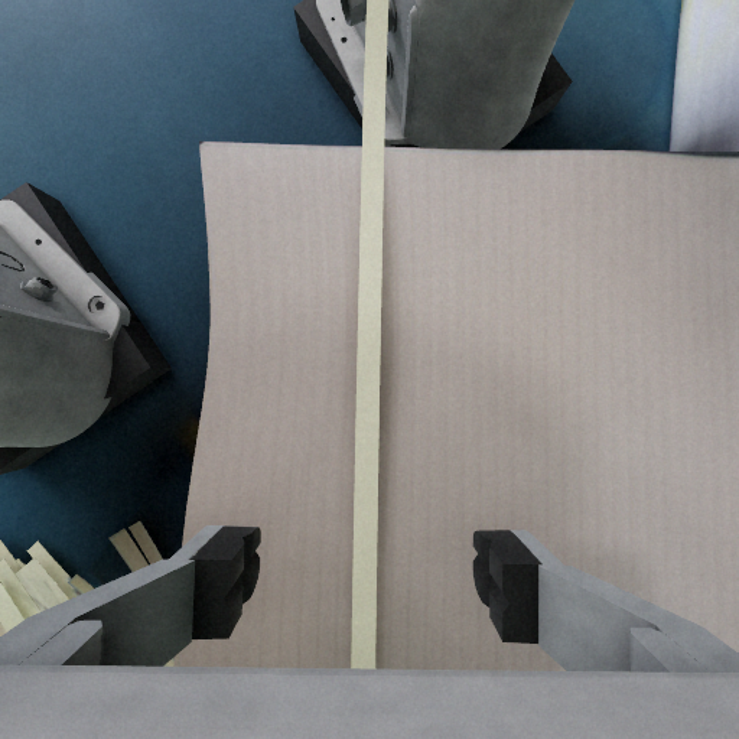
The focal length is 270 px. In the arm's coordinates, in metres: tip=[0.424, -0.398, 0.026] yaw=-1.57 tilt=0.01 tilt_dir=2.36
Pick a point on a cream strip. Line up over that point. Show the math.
Cream strip: at (364, 657)
Where the gripper would land: (367, 499)
Offset right in the image ~ 0.001 m
Offset up in the image ~ -0.064 m
Image right, in the arm's axes = (cos(yaw), sin(yaw)) = (cos(-1.57), sin(-1.57)) = (0.001, -1.000)
Image up, in the arm's axes = (-sin(yaw), cos(yaw)) = (1.000, 0.001)
Move = offset right * image right + offset up * image up = 0.001 * (0.001, -1.000) + (-0.064) * (1.000, 0.001) = (-0.064, -0.001) m
Goal = tip + move = (0.424, -0.398) + (-0.064, -0.001) = (0.360, -0.399) m
Length of the move = sqrt((-0.064)**2 + (-0.001)**2) = 0.064 m
Already lined up (within 0.02 m)? 0.064 >= 0.02, so no
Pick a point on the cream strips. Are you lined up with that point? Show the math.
Cream strips: at (127, 546)
Where the gripper would land: (367, 499)
Offset right in the image ~ -0.217 m
Offset up in the image ~ -0.109 m
Image right, in the arm's axes = (cos(yaw), sin(yaw)) = (cos(-1.57), sin(-1.57)) = (0.001, -1.000)
Image up, in the arm's axes = (-sin(yaw), cos(yaw)) = (1.000, 0.001)
Move = offset right * image right + offset up * image up = -0.217 * (0.001, -1.000) + (-0.109) * (1.000, 0.001) = (-0.109, 0.217) m
Goal = tip + move = (0.424, -0.398) + (-0.109, 0.217) = (0.315, -0.181) m
Length of the move = sqrt((-0.109)**2 + 0.217**2) = 0.243 m
Lined up (within 0.02 m)? 0.243 >= 0.02, so no
